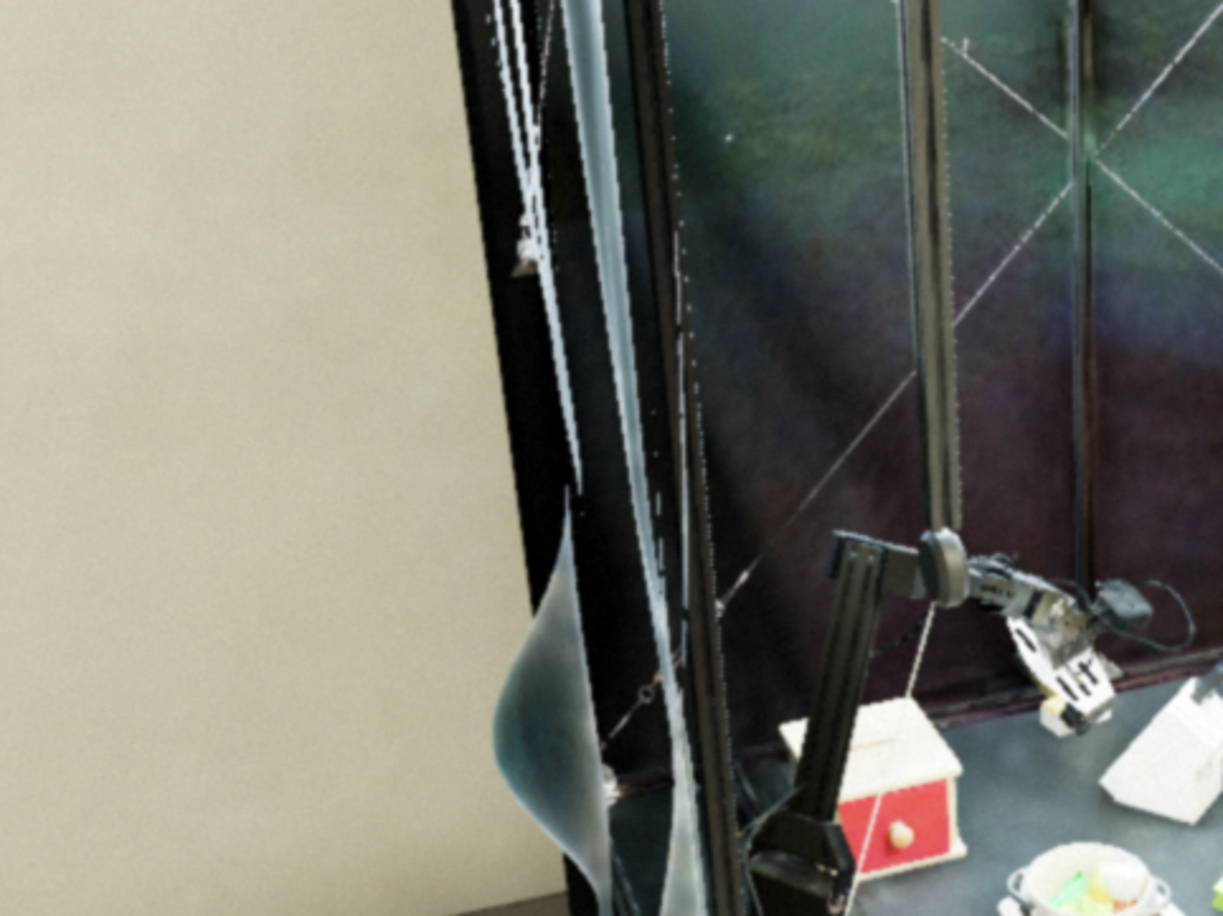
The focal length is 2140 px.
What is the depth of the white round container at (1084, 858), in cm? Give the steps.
True span ≈ 14.8 cm
Edge pixels: (1007, 885), (1166, 885)
Span in the image = 1166 − 1007 = 159 px
Depth = focal length × true span ÷ span in the image = 2140 × 14.8 ÷ 159 = 199.2 cm
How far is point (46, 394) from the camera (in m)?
2.83
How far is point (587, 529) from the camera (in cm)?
225.9
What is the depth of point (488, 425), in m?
3.00
